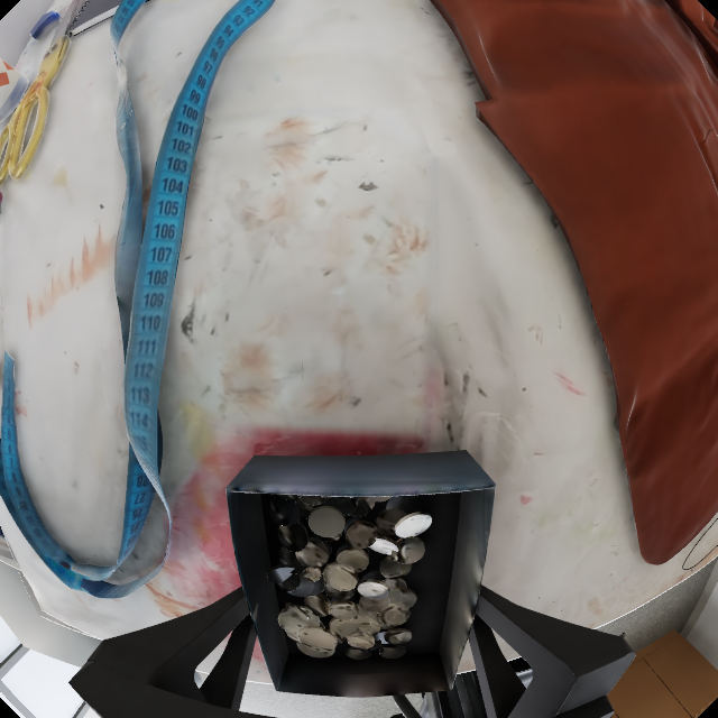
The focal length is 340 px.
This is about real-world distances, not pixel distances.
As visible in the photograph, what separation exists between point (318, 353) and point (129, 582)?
0.592ft

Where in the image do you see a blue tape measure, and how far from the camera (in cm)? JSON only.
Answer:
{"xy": [148, 302], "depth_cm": 12.4}

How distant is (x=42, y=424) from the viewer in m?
0.135

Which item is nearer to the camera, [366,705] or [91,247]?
[91,247]

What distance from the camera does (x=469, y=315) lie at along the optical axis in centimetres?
13.1

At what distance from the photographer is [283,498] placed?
0.389ft

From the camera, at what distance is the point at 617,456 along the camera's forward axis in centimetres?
13.6

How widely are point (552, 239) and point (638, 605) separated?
0.890 ft

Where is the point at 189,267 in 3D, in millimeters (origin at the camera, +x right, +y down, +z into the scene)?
(-73, -39, 130)

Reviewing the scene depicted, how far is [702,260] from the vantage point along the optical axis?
0.119m

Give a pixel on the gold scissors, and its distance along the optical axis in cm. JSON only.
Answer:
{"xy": [27, 162], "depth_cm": 11.8}

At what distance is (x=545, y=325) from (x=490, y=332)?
2.7 cm

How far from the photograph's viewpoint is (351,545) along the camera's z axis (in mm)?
116

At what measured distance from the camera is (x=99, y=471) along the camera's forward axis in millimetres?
137

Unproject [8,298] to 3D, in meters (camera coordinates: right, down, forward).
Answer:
(-0.221, -0.038, 0.130)

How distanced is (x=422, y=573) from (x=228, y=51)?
0.277 metres

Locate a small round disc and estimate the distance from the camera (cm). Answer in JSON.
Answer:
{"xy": [419, 525], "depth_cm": 11.6}

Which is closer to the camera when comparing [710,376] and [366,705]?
[710,376]

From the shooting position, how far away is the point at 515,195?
0.419 ft

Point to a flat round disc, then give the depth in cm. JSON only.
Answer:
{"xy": [336, 519], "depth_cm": 11.4}
